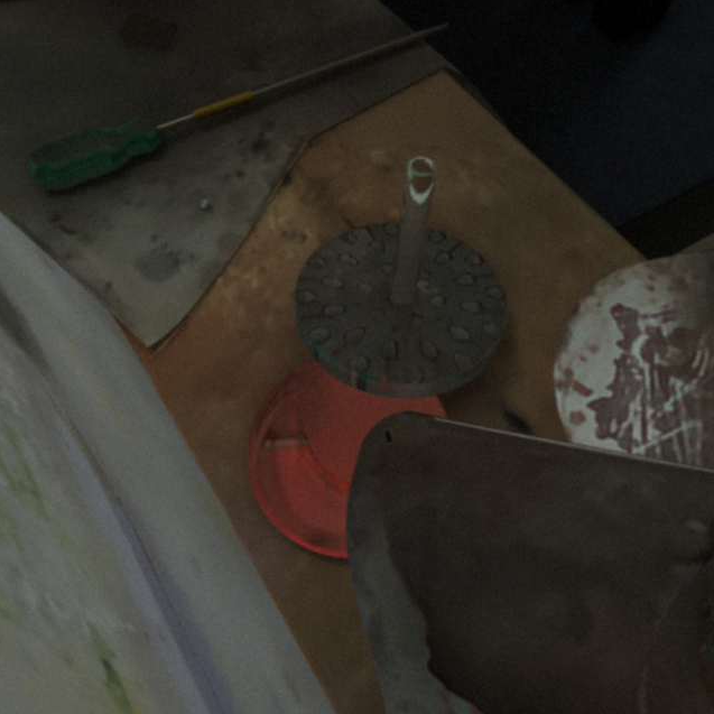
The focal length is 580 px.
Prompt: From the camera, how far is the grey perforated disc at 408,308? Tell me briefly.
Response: Approximately 354 mm.

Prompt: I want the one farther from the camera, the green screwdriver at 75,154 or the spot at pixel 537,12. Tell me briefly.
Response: The spot at pixel 537,12, I'd say.

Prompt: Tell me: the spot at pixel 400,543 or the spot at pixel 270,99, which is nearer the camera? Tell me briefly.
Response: The spot at pixel 400,543, I think.

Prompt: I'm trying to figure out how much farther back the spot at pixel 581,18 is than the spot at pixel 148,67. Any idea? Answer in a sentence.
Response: That's about 285 mm.

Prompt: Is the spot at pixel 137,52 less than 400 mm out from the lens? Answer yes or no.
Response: No

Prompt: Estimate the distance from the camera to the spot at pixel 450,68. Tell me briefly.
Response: Roughly 470 mm from the viewpoint.

